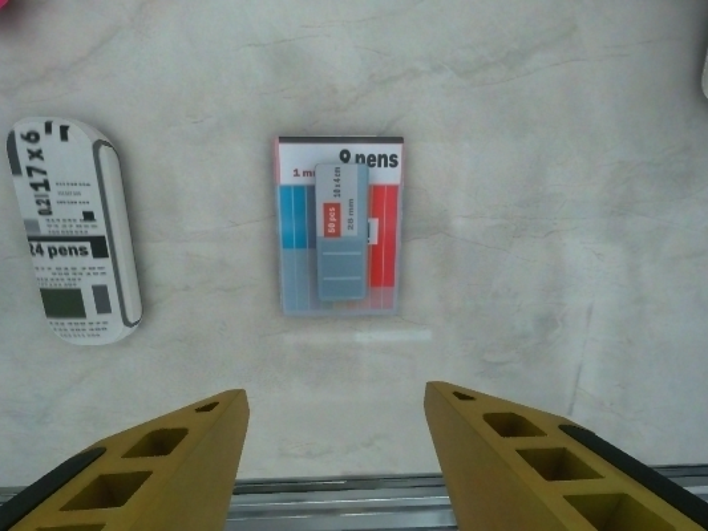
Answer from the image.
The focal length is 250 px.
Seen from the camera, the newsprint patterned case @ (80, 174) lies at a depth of 157 millimeters.
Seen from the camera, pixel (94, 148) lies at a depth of 159 millimeters.
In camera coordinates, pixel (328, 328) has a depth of 223 millimeters.
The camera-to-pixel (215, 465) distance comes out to 61 millimeters.
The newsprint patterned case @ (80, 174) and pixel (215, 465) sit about 209 millimeters from each other.
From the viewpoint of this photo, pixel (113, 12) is 164 millimeters away.
